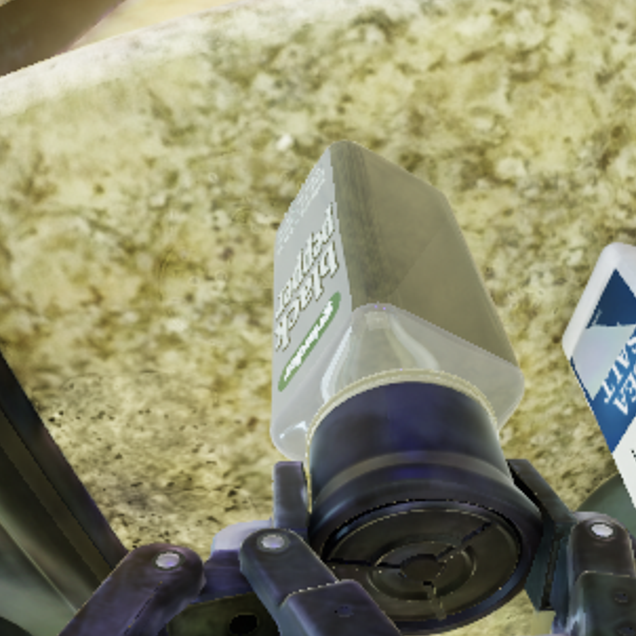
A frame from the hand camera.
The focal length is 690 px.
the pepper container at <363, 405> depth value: 15.2cm.
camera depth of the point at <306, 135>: 30.7cm.
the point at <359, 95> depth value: 29.7cm.
